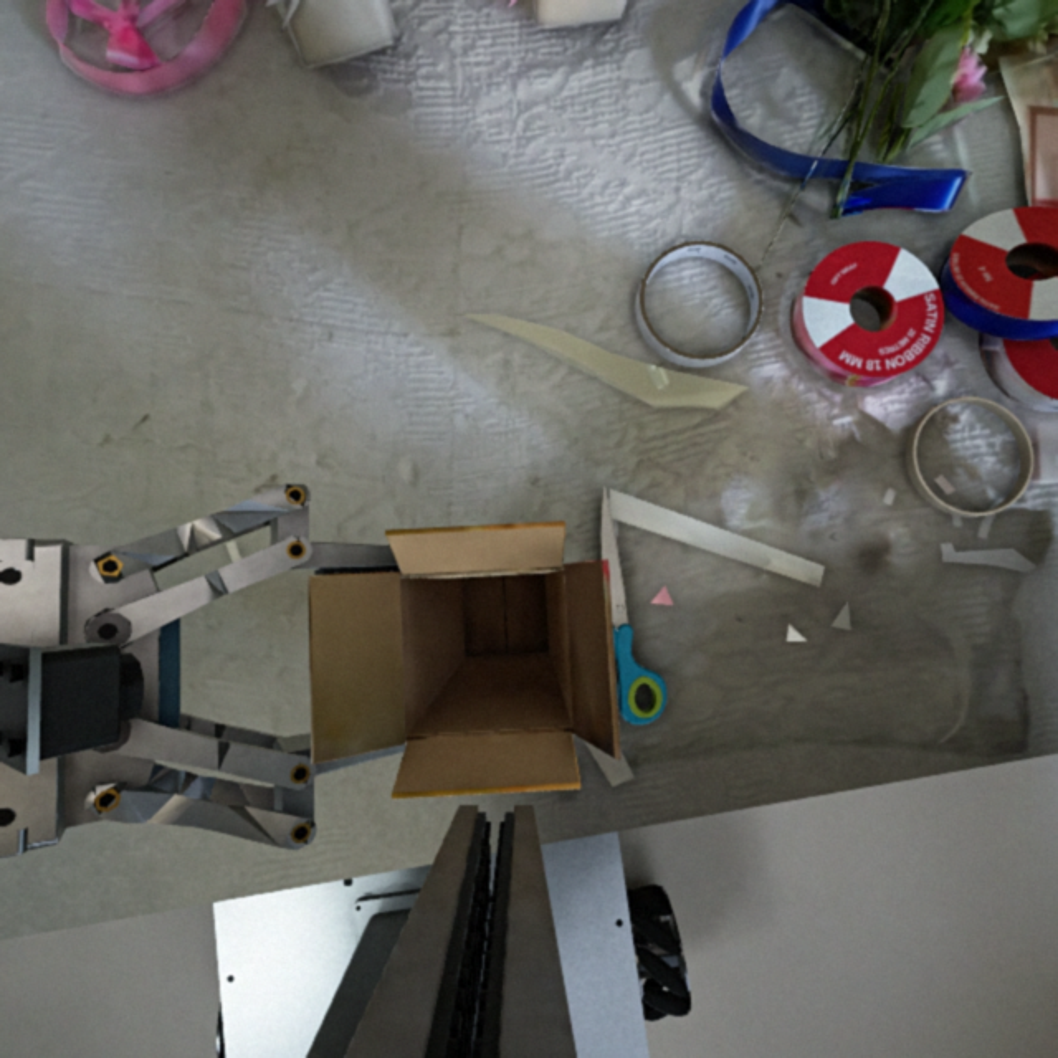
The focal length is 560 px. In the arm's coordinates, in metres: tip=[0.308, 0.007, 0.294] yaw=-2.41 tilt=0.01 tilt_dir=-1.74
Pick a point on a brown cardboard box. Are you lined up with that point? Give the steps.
Brown cardboard box: pixel (496, 668)
Going straight down, the gripper lands at: (515, 675)
Error right in the picture ≈ -0.009 m
Error up in the picture ≈ 0.014 m
Picture right, in the arm's axes = (cos(yaw), sin(yaw)) = (cos(-2.41), sin(-2.41)) = (-0.744, -0.668)
Picture up, in the arm's axes = (-sin(yaw), cos(yaw)) = (0.668, -0.744)
Move = error right × picture right + error up × picture up = -0.009 × (-0.744, -0.668) + 0.014 × (0.668, -0.744) = (0.016, -0.004) m
Target = tip + move = (0.308, 0.007) + (0.016, -0.004) = (0.324, 0.003) m
Length of the move = √(0.016² + (-0.004)²) = 0.016 m
Lined up (within 0.02 m)? 0.016 < 0.02, so yes
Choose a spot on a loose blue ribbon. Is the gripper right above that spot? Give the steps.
Loose blue ribbon: pixel (757, 151)
Going straight down, the gripper lands at: (515, 675)
Error right in the picture ≈ 0.164 m
Error up in the picture ≈ 0.350 m
Picture right, in the arm's axes = (cos(yaw), sin(yaw)) = (cos(-2.41), sin(-2.41)) = (-0.744, -0.668)
Picture up, in the arm's axes = (-sin(yaw), cos(yaw)) = (0.668, -0.744)
Move = error right × picture right + error up × picture up = 0.164 × (-0.744, -0.668) + 0.350 × (0.668, -0.744) = (0.112, -0.370) m
Target = tip + move = (0.308, 0.007) + (0.112, -0.370) = (0.420, -0.363) m
Length of the move = √(0.112² + (-0.370)²) = 0.387 m
Lined up (within 0.02 m)? 0.387 ≥ 0.02, so no
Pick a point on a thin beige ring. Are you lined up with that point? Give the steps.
Thin beige ring: pixel (991, 405)
Going straight down, the gripper lands at: (515, 675)
Error right in the picture ≈ 0.316 m
Error up in the picture ≈ 0.176 m
Picture right, in the arm's axes = (cos(yaw), sin(yaw)) = (cos(-2.41), sin(-2.41)) = (-0.744, -0.668)
Picture up, in the arm's axes = (-sin(yaw), cos(yaw)) = (0.668, -0.744)
Move = error right × picture right + error up × picture up = 0.316 × (-0.744, -0.668) + 0.176 × (0.668, -0.744) = (-0.118, -0.342) m
Target = tip + move = (0.308, 0.007) + (-0.118, -0.342) = (0.190, -0.335) m
Length of the move = √((-0.118)² + (-0.342)²) = 0.362 m
Lined up (within 0.02 m)? 0.362 ≥ 0.02, so no
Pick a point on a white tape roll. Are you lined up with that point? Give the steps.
White tape roll: pixel (663, 258)
Going straight down, the gripper lands at: (515, 675)
Error right in the picture ≈ 0.099 m
Error up in the picture ≈ 0.274 m
Picture right, in the arm's axes = (cos(yaw), sin(yaw)) = (cos(-2.41), sin(-2.41)) = (-0.744, -0.668)
Picture up, in the arm's axes = (-sin(yaw), cos(yaw)) = (0.668, -0.744)
Move = error right × picture right + error up × picture up = 0.099 × (-0.744, -0.668) + 0.274 × (0.668, -0.744) = (0.109, -0.270) m
Target = tip + move = (0.308, 0.007) + (0.109, -0.270) = (0.417, -0.263) m
Length of the move = √(0.109² + (-0.270)²) = 0.291 m
Lined up (within 0.02 m)? 0.291 ≥ 0.02, so no
